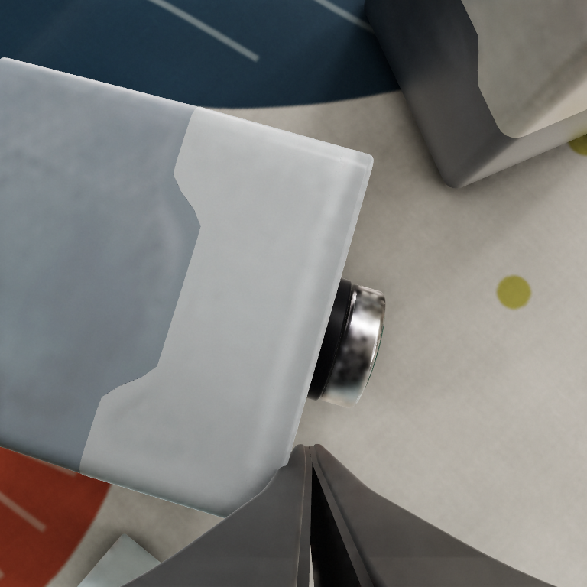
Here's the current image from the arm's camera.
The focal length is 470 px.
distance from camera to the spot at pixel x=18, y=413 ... 7.9 centimeters
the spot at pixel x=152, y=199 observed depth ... 8.2 centimeters
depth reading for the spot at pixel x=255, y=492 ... 7.8 centimeters
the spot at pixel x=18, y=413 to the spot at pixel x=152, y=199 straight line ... 4.3 centimeters
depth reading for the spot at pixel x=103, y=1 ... 15.8 centimeters
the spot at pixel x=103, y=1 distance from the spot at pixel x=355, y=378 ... 15.1 centimeters
